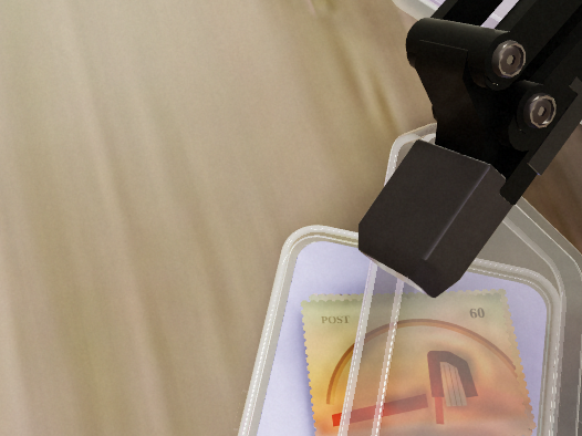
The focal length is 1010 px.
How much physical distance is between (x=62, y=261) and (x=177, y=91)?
0.054m

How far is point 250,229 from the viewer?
22.4 cm

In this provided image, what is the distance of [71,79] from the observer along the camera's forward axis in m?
0.243

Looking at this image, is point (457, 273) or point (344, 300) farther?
point (344, 300)

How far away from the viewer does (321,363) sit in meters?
0.194

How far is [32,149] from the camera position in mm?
231

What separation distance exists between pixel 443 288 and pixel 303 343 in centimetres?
5.7

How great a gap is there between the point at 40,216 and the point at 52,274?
0.051 ft

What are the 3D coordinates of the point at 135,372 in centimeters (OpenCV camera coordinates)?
(-3.2, 3.2, 20.3)

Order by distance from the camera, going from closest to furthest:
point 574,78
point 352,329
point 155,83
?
point 574,78
point 352,329
point 155,83

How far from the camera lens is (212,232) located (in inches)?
8.78

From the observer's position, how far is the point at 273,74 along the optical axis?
9.83 inches

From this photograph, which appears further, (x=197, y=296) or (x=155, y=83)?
(x=155, y=83)

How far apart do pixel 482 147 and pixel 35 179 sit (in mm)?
116

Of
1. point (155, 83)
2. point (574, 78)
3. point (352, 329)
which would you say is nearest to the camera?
point (574, 78)

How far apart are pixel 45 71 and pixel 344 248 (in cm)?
8.8

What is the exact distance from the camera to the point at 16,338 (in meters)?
0.204

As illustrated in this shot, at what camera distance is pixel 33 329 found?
0.206 metres

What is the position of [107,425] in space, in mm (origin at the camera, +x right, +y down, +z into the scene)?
(-36, 41, 196)

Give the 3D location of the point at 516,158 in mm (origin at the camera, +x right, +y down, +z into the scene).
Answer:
(32, -8, 149)

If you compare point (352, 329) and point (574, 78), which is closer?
point (574, 78)

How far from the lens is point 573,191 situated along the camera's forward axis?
0.238 m

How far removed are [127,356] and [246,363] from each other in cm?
2.4
